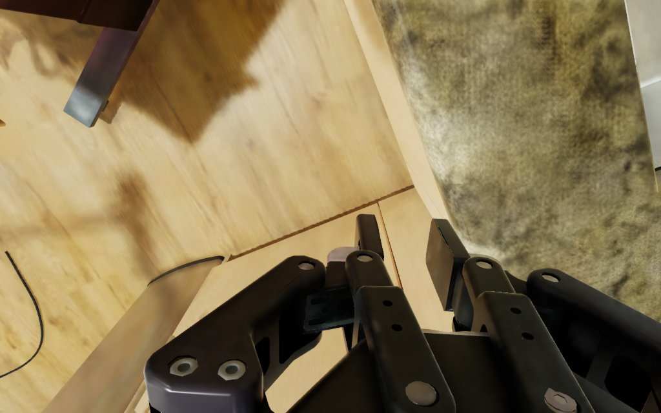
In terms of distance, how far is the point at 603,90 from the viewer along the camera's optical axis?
180mm

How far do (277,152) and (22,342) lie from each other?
3.425 ft

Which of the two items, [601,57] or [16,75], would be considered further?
[16,75]

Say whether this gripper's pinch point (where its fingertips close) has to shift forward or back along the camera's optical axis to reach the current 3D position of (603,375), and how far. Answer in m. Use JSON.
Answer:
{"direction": "back", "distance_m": 0.067}

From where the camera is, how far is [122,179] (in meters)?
1.093

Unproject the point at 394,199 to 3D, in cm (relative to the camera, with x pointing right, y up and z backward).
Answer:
(15.3, 1.8, -96.2)

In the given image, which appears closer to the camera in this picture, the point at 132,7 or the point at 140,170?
the point at 132,7

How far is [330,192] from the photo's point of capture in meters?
1.096

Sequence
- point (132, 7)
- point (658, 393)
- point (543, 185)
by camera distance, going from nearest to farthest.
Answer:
point (658, 393), point (543, 185), point (132, 7)

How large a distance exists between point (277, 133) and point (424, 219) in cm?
45.6

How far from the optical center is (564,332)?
0.127 metres

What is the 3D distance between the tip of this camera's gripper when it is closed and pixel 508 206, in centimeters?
6.5

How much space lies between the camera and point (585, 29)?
17.2 centimetres

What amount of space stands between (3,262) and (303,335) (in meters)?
1.434

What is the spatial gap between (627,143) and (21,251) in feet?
4.722

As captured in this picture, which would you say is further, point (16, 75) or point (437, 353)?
point (16, 75)

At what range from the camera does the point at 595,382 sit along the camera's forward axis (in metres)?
0.110

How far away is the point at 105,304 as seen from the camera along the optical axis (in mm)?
1232

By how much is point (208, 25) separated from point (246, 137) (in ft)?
0.903

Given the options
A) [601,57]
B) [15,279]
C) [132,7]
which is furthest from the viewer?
[15,279]

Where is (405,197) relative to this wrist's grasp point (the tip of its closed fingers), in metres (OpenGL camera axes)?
(0.146, 0.035, -0.771)

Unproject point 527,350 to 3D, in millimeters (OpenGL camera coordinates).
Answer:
(41, -30, -85)

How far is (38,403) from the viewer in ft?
4.513

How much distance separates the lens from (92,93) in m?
0.942

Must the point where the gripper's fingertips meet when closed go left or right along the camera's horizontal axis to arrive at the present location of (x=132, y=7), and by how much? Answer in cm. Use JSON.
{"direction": "left", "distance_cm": 42.7}

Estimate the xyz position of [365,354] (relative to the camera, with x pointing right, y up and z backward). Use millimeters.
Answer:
(8, -33, -91)

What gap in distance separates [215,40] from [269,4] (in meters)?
0.154
